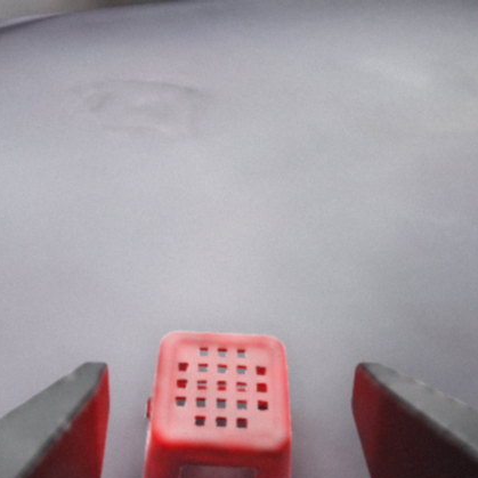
(1) Before grasping the point at (460, 8), what lateral and vertical alignment move is needed? Tell me briefly.
Solution: 0.16 m to the right and 0.09 m up, then it's aligned.
(2) Still short of the point at (460, 8) after the jaws advance 0.2 m straight ahead?
Solution: yes
(3) How far is the point at (184, 375) from me, looking through this camera? Tell me briefly.
Solution: Around 0.12 m.
